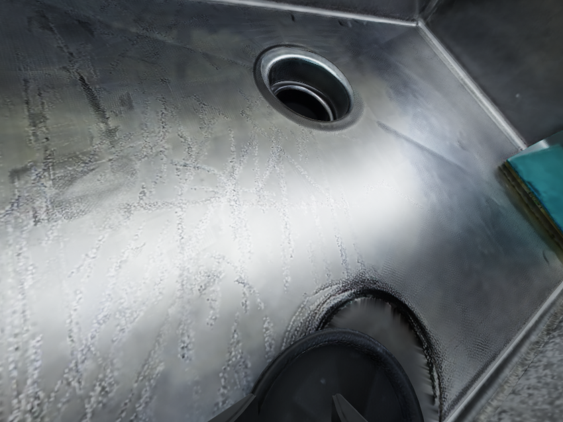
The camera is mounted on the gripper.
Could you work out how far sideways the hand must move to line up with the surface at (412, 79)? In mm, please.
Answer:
right 133
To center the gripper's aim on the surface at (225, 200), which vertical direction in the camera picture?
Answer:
up
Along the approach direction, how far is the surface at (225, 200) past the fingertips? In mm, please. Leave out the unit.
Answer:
94
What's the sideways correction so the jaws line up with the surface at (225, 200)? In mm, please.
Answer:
left 50
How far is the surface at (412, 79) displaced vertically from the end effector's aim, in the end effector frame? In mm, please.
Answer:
up 146
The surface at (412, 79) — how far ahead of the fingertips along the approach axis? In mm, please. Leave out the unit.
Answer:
288
